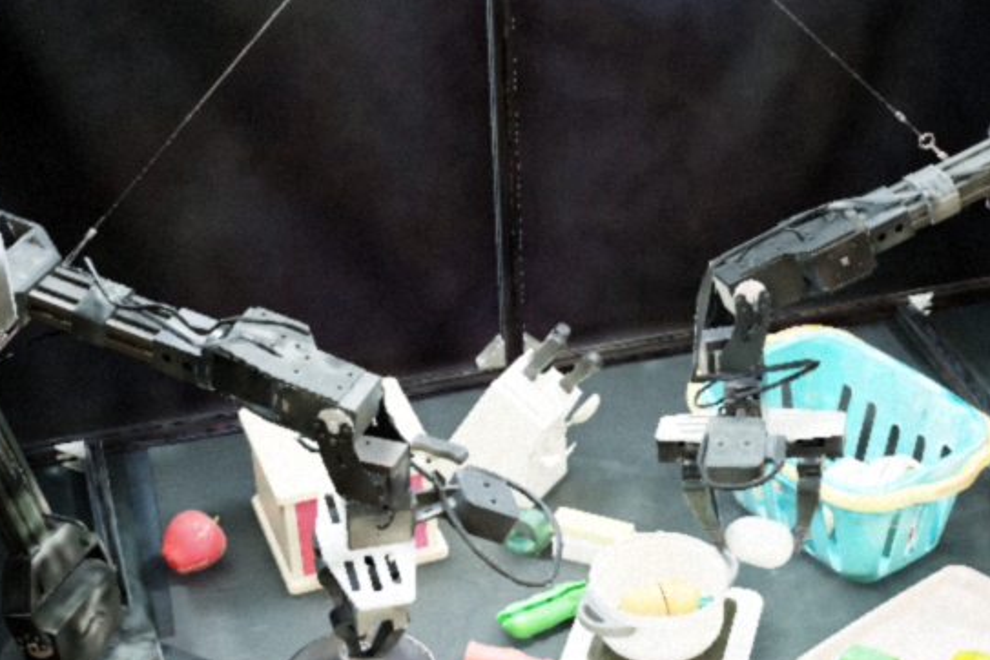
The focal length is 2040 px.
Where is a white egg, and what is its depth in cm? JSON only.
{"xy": [775, 547], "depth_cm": 166.1}
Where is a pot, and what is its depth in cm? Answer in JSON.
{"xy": [631, 631], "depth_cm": 167.4}
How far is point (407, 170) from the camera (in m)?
1.970
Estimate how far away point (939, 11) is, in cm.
205.0
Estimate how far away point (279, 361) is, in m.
1.380
